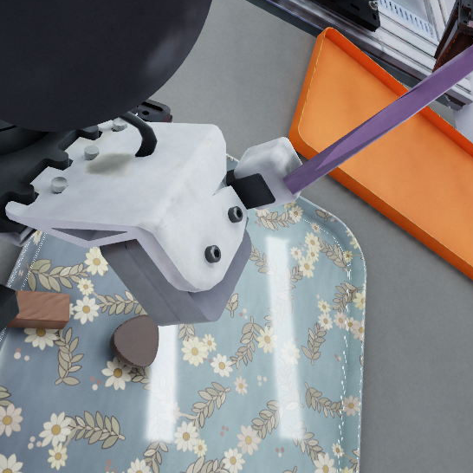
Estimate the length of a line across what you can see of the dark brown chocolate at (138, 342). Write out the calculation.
Physical size: about 3.2 cm
Edges: (120, 324), (154, 358)
Size in the image = sqrt((154 - 120)^2 + (358 - 324)^2) = 48 px
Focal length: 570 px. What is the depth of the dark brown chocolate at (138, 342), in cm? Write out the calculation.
Distance = focal length * physical size / size in the image = 570 * 3.2 / 48 = 38.0 cm
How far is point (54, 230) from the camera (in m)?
0.173
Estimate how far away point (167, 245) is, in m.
0.160
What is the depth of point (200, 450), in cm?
37.9
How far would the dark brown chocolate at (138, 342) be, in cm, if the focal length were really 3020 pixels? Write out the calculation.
Distance = focal length * physical size / size in the image = 3020 * 3.2 / 48 = 201.3 cm
